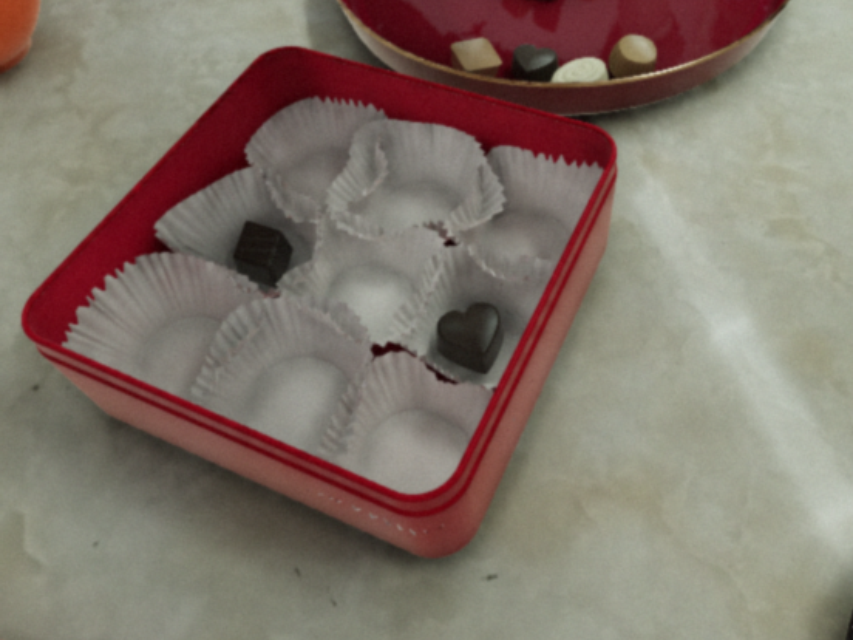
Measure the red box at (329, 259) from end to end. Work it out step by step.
Actual size ≈ 19.4 cm
Edge pixels: (145, 176), (554, 362)
Size in pixels = √((554 − 145)² + (362 − 176)²) = 449 px
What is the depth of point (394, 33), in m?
0.45
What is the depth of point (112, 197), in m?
0.38
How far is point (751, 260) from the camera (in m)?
0.34
